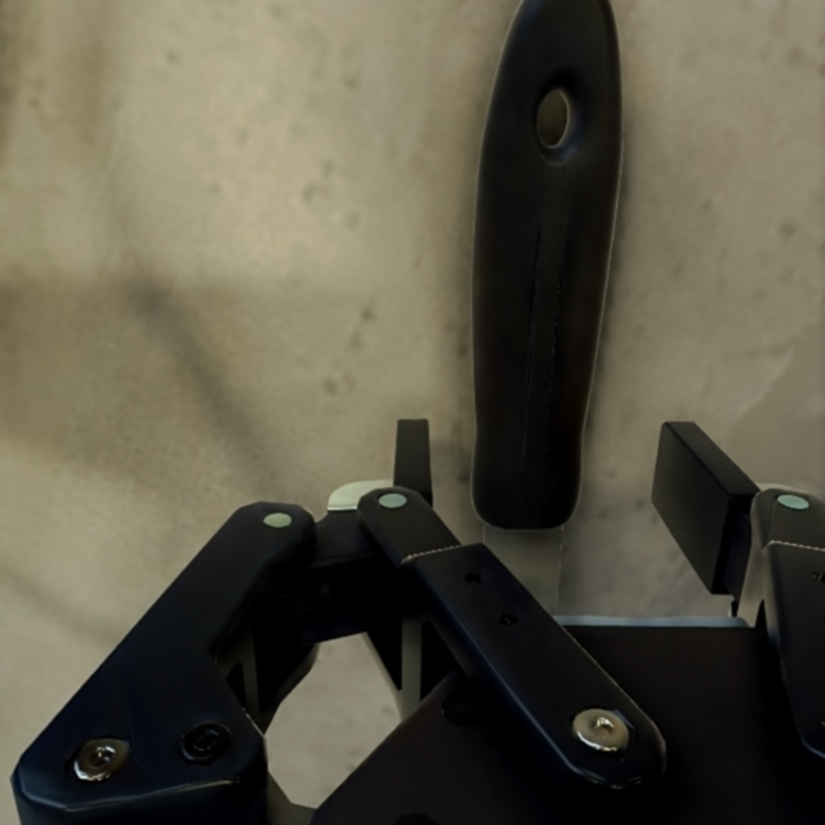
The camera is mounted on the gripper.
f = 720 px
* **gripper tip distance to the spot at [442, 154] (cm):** 7.3
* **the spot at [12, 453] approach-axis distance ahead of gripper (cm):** 1.8
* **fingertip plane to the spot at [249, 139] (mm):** 21
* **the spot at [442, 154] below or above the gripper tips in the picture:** above
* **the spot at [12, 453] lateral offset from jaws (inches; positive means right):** -5.3
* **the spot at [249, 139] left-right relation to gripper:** left
